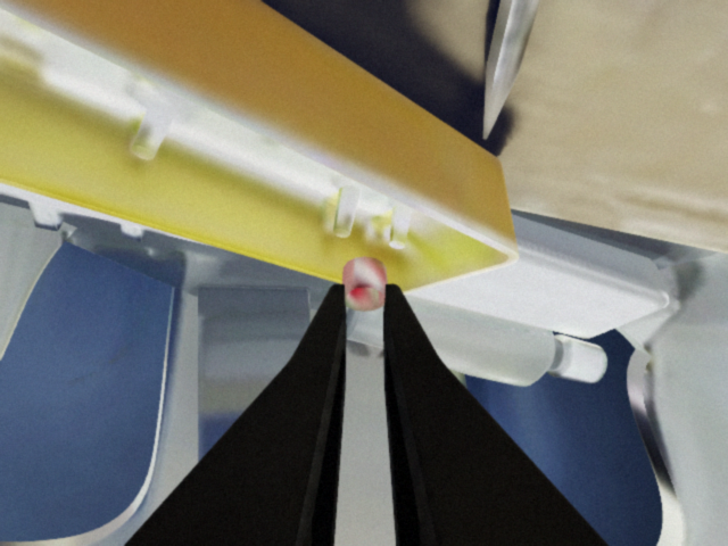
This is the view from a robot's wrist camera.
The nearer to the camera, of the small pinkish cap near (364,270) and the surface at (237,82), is the surface at (237,82).
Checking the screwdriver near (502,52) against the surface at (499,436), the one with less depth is the surface at (499,436).
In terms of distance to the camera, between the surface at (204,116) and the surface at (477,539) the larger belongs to the surface at (204,116).
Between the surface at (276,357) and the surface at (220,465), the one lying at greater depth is the surface at (276,357).
